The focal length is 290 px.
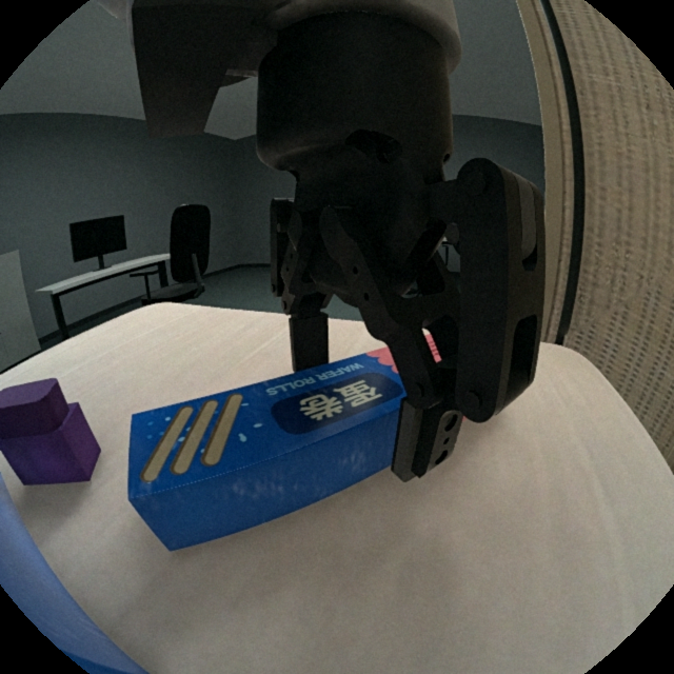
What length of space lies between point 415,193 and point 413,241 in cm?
1.4

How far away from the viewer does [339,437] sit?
108 mm

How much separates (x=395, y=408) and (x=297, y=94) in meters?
0.123

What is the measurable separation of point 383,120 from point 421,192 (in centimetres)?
2.3

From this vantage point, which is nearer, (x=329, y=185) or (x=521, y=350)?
(x=521, y=350)

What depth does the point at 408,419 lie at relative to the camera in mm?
86

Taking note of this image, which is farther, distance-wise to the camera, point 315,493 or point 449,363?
point 315,493

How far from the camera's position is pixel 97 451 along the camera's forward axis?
0.415 ft

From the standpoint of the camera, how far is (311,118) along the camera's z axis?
0.206 ft

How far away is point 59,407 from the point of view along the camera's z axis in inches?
3.92

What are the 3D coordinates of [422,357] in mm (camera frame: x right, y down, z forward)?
(23, 5, 75)

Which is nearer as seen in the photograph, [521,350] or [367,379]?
[521,350]

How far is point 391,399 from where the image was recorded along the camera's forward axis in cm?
12.8

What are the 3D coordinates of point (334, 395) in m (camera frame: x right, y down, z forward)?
(-0.001, 0.027, 0.132)

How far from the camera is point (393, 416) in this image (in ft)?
0.399

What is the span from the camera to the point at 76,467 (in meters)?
0.102

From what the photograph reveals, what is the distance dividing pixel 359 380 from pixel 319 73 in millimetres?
131
